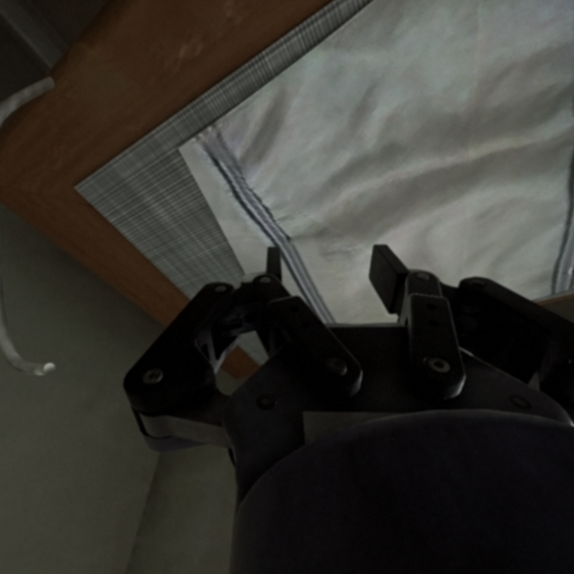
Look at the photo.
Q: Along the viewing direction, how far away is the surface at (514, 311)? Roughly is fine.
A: 0.10 m.
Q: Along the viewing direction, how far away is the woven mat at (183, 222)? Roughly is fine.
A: 0.28 m.
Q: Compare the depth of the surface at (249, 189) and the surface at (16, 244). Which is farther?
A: The surface at (16, 244).
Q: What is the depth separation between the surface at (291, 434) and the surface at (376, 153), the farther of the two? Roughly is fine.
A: 0.16 m.
